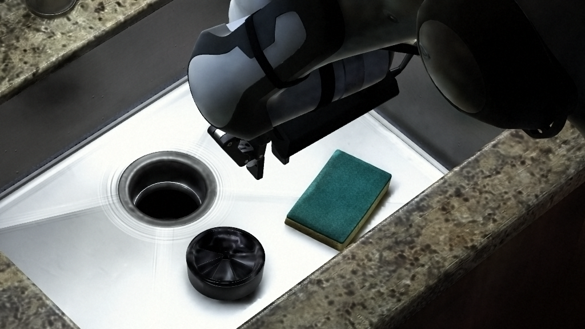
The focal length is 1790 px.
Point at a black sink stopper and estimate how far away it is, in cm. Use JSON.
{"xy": [241, 283], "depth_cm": 193.7}
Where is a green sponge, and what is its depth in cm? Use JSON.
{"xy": [350, 205], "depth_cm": 202.7}
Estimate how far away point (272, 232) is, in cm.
202.4
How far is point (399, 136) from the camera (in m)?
2.116
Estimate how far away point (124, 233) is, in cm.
201.4
